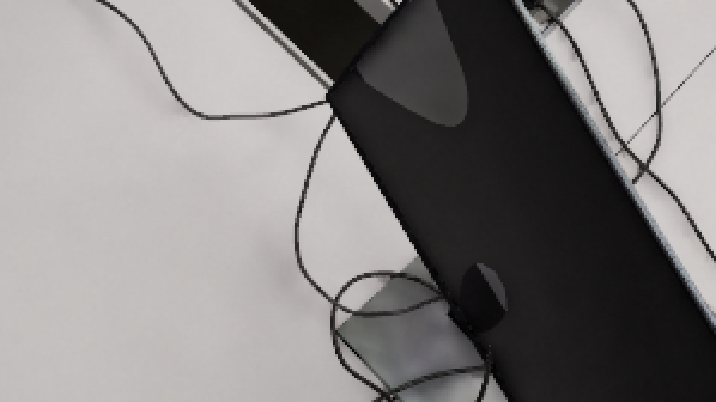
Q: What is the distance between the camera and the spot at (434, 63)?
A: Around 8.0 feet.
Q: How far is the spot at (434, 63) located from the spot at (209, 125)?
A: Around 1.3 feet.
Q: The spot at (204, 228) — depth?
A: Around 8.8 feet.
Q: Next: depth of the spot at (209, 125) minus depth of the spot at (489, 10).
A: Around 1.2 feet.
Q: In this photo, does the spot at (96, 187) lie less than 20 feet from the point the shot was taken from?
A: Yes.
Q: If you stretched a string from the spot at (61, 195) straight to the spot at (204, 228), how long would it be?
A: Around 0.6 feet.
Q: Range to the spot at (61, 195)?
A: Around 8.6 feet.
